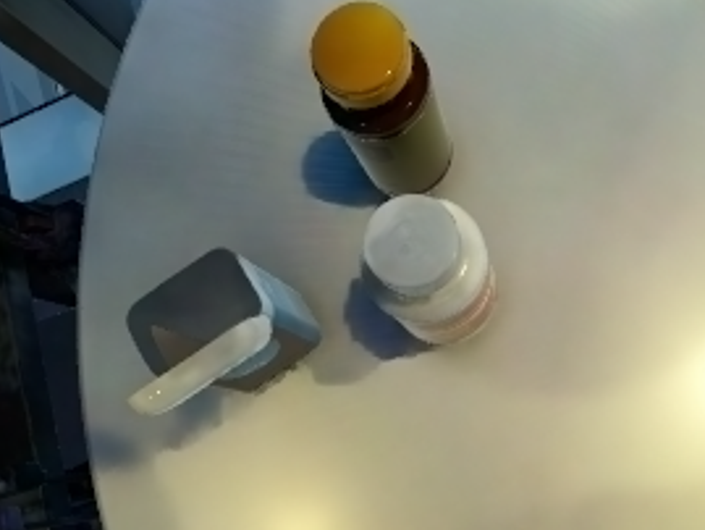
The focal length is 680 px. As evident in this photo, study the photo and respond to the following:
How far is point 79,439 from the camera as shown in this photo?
1.37 metres

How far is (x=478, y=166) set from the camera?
1.229 feet

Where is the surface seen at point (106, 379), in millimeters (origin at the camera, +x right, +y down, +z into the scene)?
(-136, 70, 405)

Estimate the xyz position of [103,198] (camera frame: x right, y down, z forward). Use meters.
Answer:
(-0.142, -0.034, 0.437)

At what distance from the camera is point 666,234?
0.34 metres

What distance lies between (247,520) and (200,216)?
0.17 m

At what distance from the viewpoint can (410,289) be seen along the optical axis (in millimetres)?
268

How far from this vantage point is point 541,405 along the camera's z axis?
1.084ft

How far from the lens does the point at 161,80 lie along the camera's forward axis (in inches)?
17.61

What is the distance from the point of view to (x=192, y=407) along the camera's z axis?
385 millimetres

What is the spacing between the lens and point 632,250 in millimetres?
338

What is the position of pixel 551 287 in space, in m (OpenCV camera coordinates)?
(0.107, 0.014, 0.345)

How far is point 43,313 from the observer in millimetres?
1595
